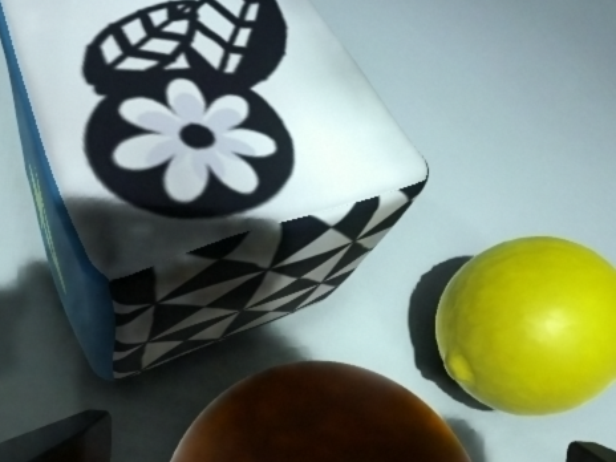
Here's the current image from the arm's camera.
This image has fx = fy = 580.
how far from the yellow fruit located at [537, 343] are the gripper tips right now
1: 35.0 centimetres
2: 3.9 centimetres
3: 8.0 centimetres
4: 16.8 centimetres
3
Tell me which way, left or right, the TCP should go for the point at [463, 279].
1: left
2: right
2
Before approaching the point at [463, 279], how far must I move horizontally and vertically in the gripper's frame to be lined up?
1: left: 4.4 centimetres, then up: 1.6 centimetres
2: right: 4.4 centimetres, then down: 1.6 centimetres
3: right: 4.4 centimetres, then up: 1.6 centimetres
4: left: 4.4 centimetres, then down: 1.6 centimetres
3
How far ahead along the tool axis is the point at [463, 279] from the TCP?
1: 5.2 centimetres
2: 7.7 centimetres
2
